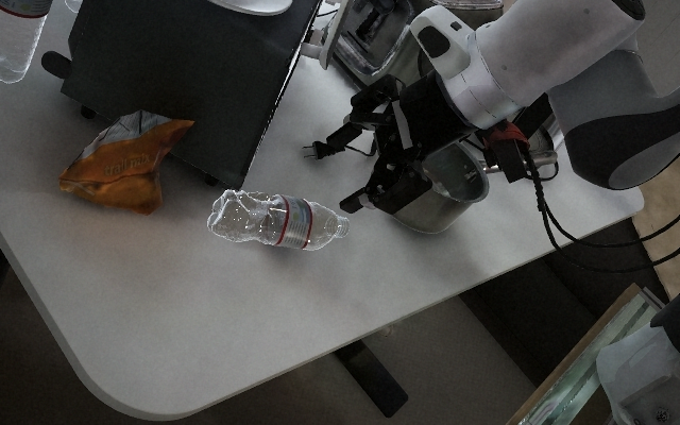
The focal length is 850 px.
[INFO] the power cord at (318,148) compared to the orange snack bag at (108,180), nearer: the orange snack bag
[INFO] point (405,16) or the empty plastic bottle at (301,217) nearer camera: the empty plastic bottle at (301,217)
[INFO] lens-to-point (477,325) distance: 2336 millimetres
